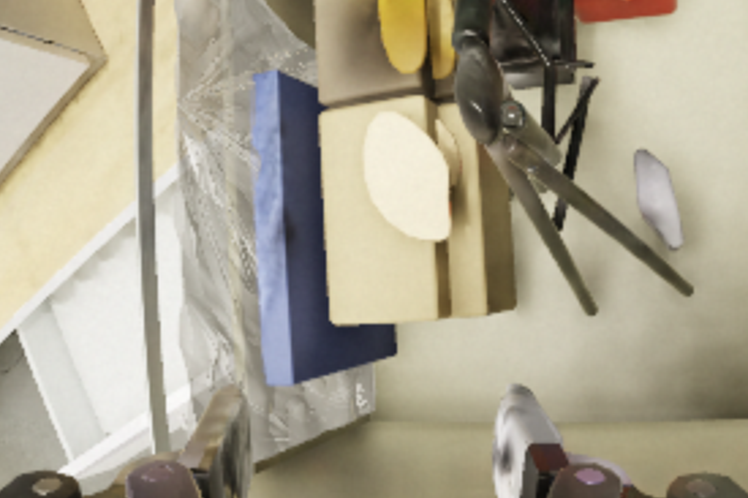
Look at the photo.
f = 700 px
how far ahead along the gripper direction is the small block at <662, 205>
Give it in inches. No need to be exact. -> 8 inches.
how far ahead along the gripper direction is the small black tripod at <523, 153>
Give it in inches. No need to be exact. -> 5 inches.
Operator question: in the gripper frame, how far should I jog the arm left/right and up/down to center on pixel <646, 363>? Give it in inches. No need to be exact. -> Go 7 inches right and 3 inches down.
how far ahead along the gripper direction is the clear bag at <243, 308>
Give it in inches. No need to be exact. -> 8 inches.
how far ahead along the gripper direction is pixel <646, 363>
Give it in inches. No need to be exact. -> 10 inches.
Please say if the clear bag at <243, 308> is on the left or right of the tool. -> Left.
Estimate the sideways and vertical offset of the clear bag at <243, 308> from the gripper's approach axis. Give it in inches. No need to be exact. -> 3 inches left; 1 inch down.
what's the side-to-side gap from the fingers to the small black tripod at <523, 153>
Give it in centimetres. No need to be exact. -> 6 centimetres right.
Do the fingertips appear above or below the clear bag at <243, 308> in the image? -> In the image, the fingertips are below the clear bag at <243, 308>.
